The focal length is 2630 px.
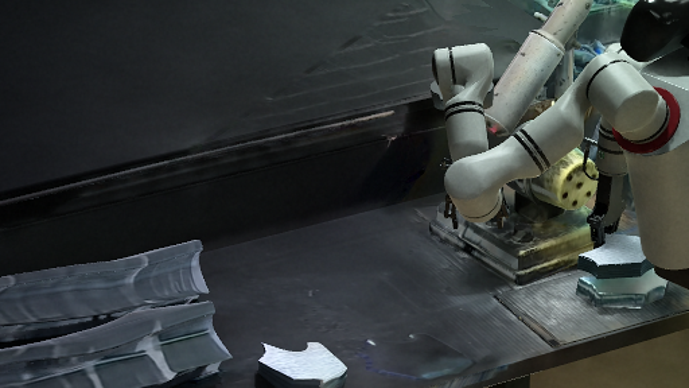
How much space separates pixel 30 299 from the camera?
4.186m

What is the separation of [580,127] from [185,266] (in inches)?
31.46

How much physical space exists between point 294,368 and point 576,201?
2.081 ft

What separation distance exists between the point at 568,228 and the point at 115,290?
0.789 meters

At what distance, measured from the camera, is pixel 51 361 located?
3.990 metres

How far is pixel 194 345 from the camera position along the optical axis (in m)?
4.097

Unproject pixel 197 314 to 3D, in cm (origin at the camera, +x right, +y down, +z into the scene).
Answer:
(-23.0, 18.8, 410.2)

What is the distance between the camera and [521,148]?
380.2 centimetres

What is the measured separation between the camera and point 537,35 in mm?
4289

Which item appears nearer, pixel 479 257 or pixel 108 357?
pixel 108 357

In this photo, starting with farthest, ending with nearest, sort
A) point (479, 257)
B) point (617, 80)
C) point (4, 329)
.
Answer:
1. point (479, 257)
2. point (4, 329)
3. point (617, 80)

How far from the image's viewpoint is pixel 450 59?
389.1cm

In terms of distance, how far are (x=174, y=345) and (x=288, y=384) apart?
0.623 ft

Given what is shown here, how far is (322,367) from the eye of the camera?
406.6 cm

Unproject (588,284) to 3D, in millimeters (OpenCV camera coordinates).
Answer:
(403, 150, 4339)

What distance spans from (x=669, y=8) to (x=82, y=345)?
1.022 m

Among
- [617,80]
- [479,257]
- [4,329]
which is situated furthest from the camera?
[479,257]

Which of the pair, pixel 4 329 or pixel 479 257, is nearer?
pixel 4 329

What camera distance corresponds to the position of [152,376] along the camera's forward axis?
4032 millimetres

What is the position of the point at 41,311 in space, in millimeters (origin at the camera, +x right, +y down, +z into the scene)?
(-481, 187, 4171)

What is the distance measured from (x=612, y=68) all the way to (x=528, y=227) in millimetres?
651

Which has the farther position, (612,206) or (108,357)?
(612,206)

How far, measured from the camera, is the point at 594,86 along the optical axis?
12.514ft
